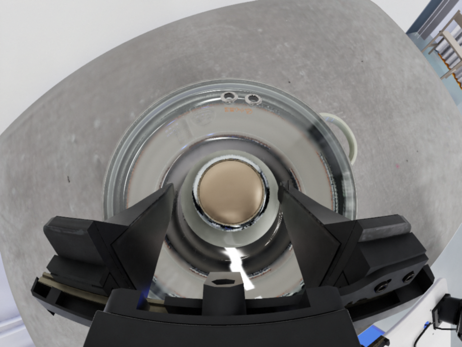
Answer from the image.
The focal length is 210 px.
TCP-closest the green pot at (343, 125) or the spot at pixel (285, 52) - The green pot at (343, 125).
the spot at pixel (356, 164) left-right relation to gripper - Right.
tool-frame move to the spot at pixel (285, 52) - Right: 11.8 cm, then up: 12.4 cm, then forward: 32.8 cm.
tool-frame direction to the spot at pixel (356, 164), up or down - Down.
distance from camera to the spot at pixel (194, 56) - 36.8 cm.
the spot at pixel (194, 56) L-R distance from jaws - Left: 6.7 cm.
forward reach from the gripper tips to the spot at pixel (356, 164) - 17.5 cm.
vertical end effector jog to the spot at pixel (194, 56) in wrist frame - Up: 11.2 cm.
